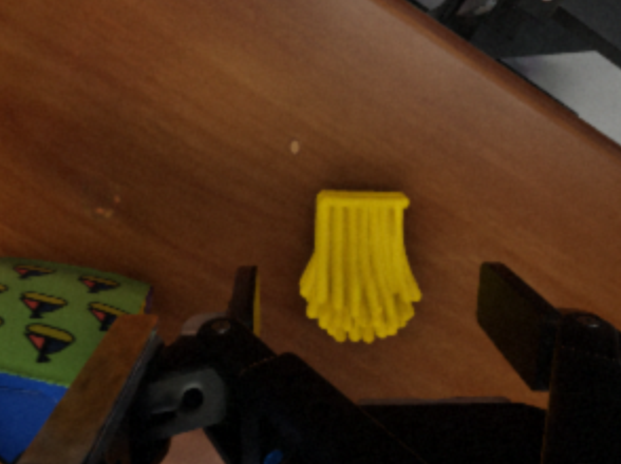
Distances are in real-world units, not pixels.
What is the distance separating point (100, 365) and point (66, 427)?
0.016m

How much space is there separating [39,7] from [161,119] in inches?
2.65

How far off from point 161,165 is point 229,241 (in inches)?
1.82

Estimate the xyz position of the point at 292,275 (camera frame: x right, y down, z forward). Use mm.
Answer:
(-9, 19, 232)

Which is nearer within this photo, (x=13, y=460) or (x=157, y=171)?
(x=13, y=460)

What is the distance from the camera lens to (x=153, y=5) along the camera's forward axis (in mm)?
188

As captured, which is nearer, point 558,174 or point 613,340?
point 613,340

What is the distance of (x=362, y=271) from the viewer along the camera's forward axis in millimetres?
210

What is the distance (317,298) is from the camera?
0.689 ft

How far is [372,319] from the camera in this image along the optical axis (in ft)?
0.710

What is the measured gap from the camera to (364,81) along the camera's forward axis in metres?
0.204

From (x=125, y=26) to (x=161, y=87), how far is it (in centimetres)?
2.9

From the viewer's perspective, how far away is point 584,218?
0.232 m

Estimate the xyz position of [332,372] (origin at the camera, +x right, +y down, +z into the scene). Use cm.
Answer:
(1.0, 6.7, 25.0)

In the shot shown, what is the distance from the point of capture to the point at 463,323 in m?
0.246

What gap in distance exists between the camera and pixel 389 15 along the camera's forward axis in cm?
19.6
